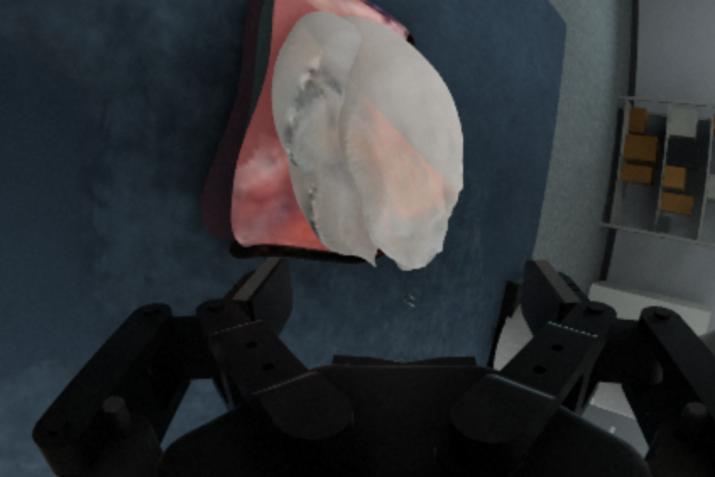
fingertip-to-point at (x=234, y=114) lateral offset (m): left 0.101
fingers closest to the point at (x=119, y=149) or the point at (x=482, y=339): point at (x=119, y=149)
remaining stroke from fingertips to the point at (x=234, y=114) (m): 0.086
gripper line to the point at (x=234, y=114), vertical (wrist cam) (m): up 0.061
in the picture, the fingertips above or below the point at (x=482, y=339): above
